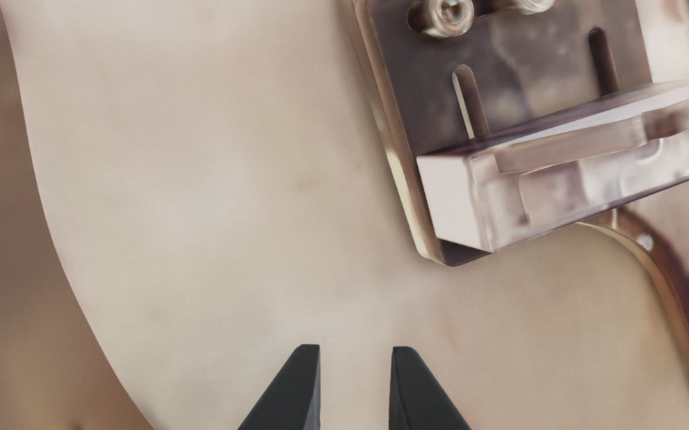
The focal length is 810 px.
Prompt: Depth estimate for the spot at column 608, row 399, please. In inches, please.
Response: 6.7 inches from the camera.

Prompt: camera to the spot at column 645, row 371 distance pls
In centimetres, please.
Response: Roughly 17.3 centimetres from the viewpoint.

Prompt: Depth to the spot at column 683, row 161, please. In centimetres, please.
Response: Depth: 12.9 centimetres.

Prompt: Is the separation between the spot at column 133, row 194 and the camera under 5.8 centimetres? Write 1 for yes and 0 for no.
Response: 0

